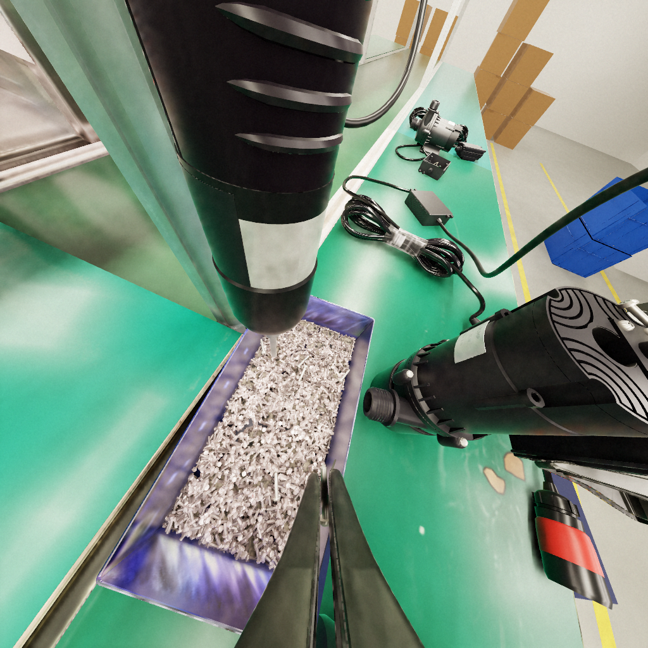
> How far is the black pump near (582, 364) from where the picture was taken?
~7.0 cm
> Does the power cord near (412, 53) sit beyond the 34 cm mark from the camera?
No
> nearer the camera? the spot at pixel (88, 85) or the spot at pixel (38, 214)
The spot at pixel (88, 85)
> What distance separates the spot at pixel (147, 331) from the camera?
~18.6 cm
